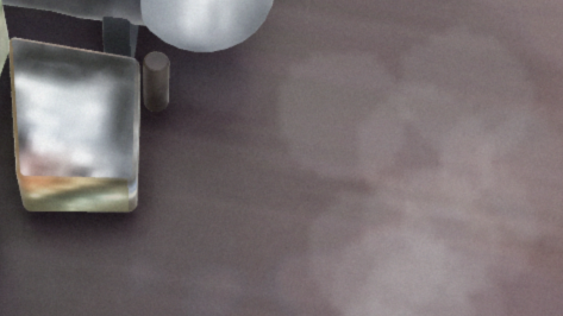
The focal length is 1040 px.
**Question:** Please report the distance between the lens and the dark battery at (152,65). Reply in plain English.
**Answer:** I'd say 39.5 centimetres.

**Question:** what depth is the spot at pixel (125,54) at
Reply in plain English.
**Answer:** 41.5 centimetres, roughly.

**Question:** How far back from the lens is the small shiny box at (60,147)? Reply in plain English.
**Answer:** That's 37.4 centimetres.

**Question:** Checking: how far is the dark battery at (152,65) from the small shiny box at (60,147)? Reply in plain English.
**Answer:** Around 4.9 centimetres, point to point.

**Question:** If I'm looking through this camera, how far away is the spot at pixel (131,12)? Reply in plain English.
**Answer:** Roughly 40.1 centimetres.

**Question:** please estimate depth for the spot at pixel (169,24)
Reply in plain English.
**Answer:** Roughly 39.4 centimetres from the viewpoint.

**Question:** How far into the scene is the spot at pixel (112,149), counting from the camera? Reply in plain English.
**Answer:** Estimated at 37.6 centimetres.

**Question:** What is the true 3D distance from the spot at pixel (131,12) to the spot at pixel (112,149)? Reply in plain English.
**Answer:** My estimate is 5.9 centimetres.

